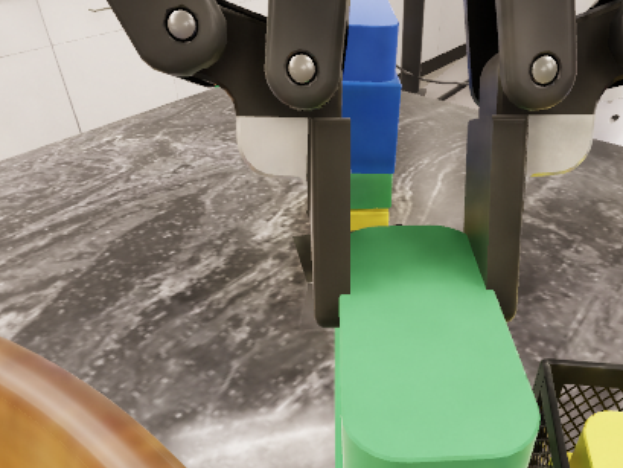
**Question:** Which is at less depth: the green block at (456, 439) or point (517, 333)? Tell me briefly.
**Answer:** I'd say the green block at (456, 439).

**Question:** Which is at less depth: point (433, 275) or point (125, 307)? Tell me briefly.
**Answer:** I'd say point (433, 275).

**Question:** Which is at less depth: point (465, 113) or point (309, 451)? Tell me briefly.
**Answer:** I'd say point (309, 451).

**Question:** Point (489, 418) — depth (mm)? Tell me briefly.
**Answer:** About 72mm from the camera.

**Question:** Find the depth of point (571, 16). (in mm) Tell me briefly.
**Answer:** The camera is 87mm from point (571, 16).

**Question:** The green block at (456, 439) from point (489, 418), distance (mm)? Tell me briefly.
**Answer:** Roughly 6mm.

